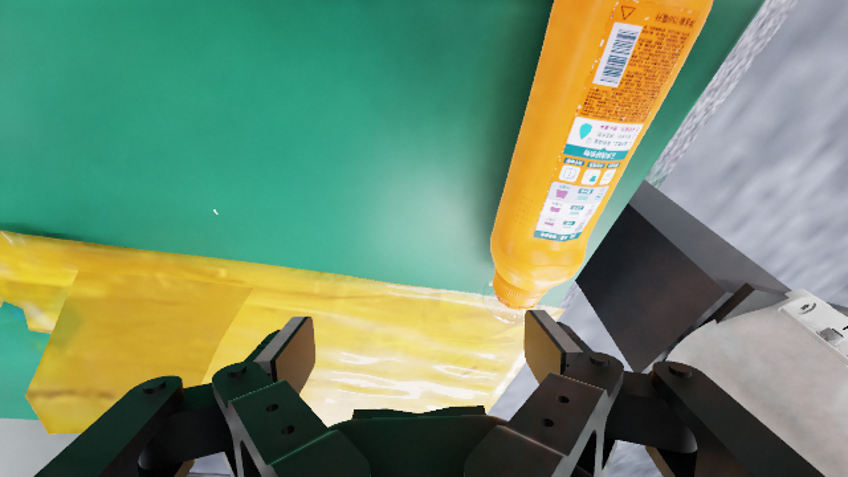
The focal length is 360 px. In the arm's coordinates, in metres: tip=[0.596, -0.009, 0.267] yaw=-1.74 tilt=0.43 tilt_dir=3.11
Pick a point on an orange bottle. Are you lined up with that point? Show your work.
Orange bottle: pixel (559, 162)
Going straight down, the gripper lands at: (403, 152)
Gap right in the image ≈ 0.110 m
Gap up in the image ≈ 0.014 m (as if seen from straight overhead; perspective puts the point's pixel below the landing spot)
Image right, in the arm's axes = (cos(yaw), sin(yaw)) = (cos(-1.74), sin(-1.74)) = (-0.168, -0.986)
Image up, in the arm's axes = (-sin(yaw), cos(yaw)) = (0.986, -0.168)
Move = gap right · image right + gap up · image up = 0.110 · (-0.168, -0.986) + 0.014 · (0.986, -0.168) = (-0.005, -0.111) m
New position = tip + move = (0.596, -0.009) + (-0.005, -0.111) = (0.591, -0.120) m
Length of the move = √((-0.005)² + (-0.111)²) = 0.111 m
Lined up (within 0.02 m)? 0.111 ≥ 0.02, so no
